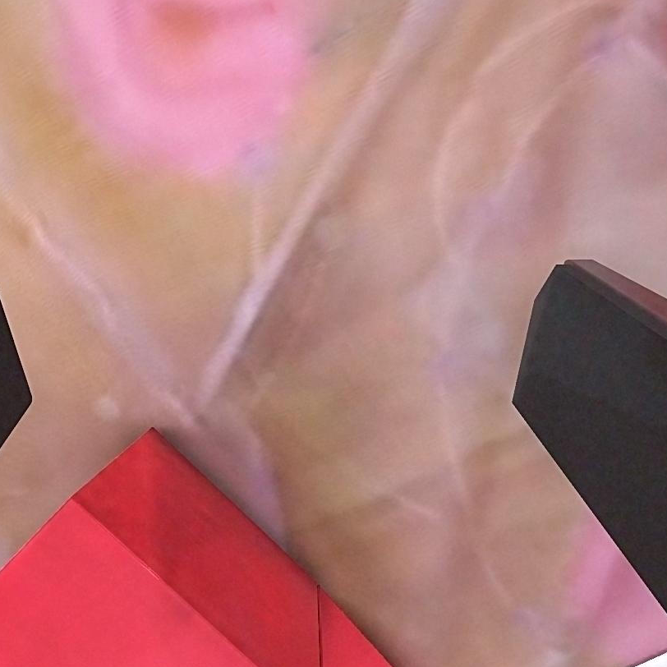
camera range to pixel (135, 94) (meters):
0.14
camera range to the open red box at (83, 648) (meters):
0.09
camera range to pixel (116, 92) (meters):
0.14
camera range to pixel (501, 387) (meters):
0.15
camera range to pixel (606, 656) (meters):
0.16
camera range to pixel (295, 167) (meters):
0.14
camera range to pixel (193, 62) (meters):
0.14
